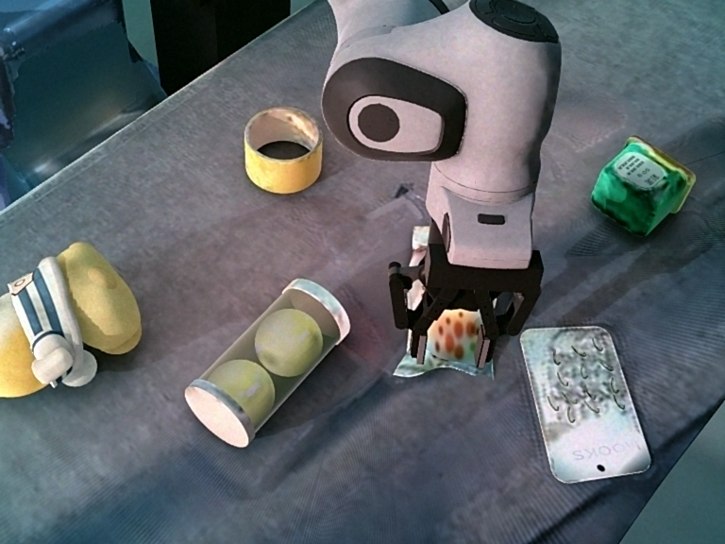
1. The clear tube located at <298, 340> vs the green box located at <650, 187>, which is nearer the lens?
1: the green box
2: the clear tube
2
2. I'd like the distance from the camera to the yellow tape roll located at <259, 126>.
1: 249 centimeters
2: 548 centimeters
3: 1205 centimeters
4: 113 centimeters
4
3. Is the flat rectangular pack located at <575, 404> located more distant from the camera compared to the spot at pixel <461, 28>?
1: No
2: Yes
2
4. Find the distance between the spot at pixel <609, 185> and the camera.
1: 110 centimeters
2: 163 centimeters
1
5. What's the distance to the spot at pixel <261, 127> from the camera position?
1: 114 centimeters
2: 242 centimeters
1
